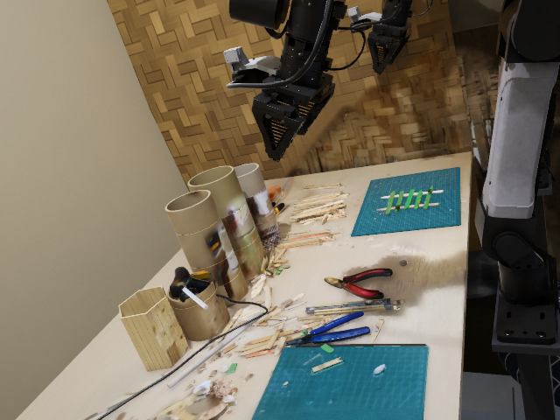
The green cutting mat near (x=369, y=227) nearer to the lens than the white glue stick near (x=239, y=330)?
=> No
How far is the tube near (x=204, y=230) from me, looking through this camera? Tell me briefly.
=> Somewhere near 85.8cm.
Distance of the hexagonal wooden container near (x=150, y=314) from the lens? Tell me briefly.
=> 76.4cm or so.
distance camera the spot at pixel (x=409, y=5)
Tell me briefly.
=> Estimated at 104.2cm.
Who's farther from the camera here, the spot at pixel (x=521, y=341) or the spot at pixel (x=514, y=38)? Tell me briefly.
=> the spot at pixel (x=521, y=341)
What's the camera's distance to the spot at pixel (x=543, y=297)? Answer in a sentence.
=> The camera is 66.8cm from the spot at pixel (x=543, y=297).
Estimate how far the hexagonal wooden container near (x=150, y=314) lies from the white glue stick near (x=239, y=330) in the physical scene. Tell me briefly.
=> About 15.1cm apart.
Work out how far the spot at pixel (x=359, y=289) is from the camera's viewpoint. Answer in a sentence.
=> Its depth is about 82.9cm.
